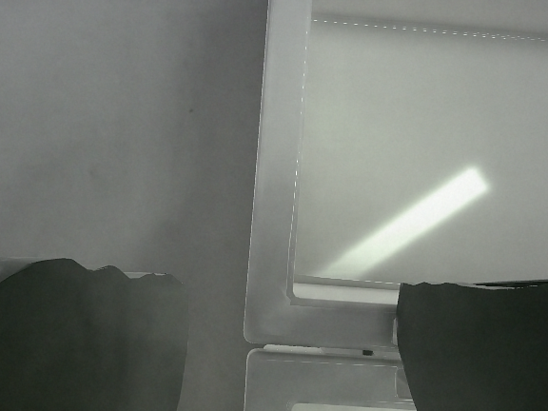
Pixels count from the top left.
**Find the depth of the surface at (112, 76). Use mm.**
The camera is separated from the surface at (112, 76) by 193 mm.

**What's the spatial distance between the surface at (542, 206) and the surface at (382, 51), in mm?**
The estimated distance from the surface at (382, 51) to the surface at (542, 206) is 81 mm.

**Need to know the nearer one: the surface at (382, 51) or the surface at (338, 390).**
Out of the surface at (382, 51) and the surface at (338, 390), closest to the camera is the surface at (338, 390).

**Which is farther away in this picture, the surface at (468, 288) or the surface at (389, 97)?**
In terms of distance to the camera, between the surface at (468, 288) and the surface at (389, 97) the larger belongs to the surface at (389, 97).

